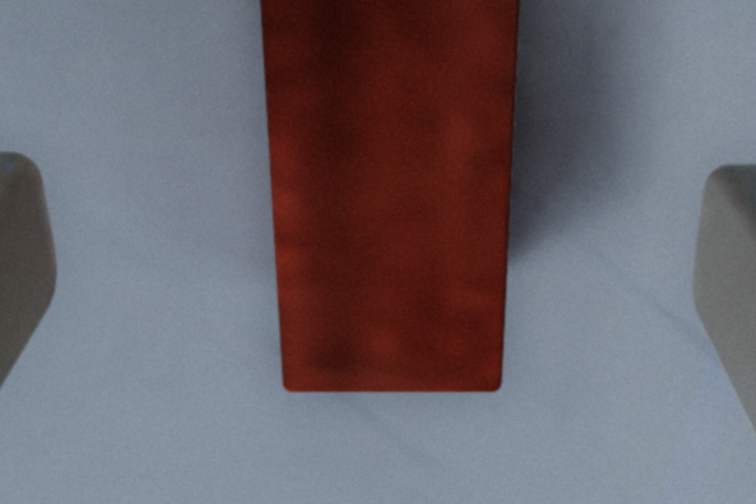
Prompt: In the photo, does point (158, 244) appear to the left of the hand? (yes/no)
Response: yes

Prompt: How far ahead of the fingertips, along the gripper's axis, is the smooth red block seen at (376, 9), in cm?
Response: Something like 1.1 cm.

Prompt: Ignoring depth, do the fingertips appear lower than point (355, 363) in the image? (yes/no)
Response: No.

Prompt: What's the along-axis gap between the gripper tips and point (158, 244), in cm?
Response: Point (158, 244) is 4.0 cm ahead.

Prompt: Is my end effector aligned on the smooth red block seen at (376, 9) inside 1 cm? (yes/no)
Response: no

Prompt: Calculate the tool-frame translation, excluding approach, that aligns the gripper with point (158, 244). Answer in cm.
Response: Shift 3.5 cm left and 2.4 cm down.

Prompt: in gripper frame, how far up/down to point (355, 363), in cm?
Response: The gripper should go 2.5 cm down.

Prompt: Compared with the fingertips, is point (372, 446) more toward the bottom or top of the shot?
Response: Point (372, 446) is closer to the bottom edge than the fingertips.

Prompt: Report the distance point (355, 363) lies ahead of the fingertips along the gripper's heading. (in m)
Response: 0.011 m in the pointing direction.

